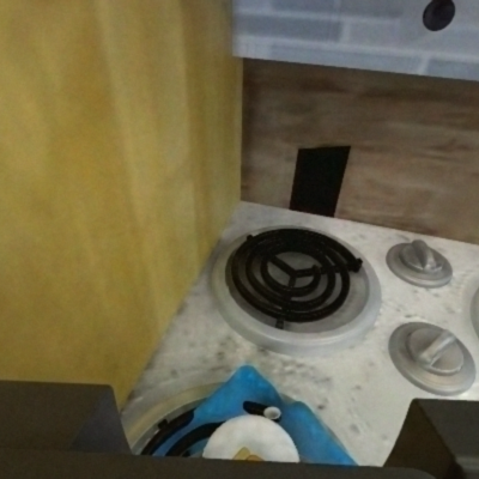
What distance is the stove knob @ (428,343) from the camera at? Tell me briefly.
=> It's about 23.7 cm away.
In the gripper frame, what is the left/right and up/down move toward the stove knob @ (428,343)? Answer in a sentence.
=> Move the gripper 11.8 cm to the right and 1.1 cm down.
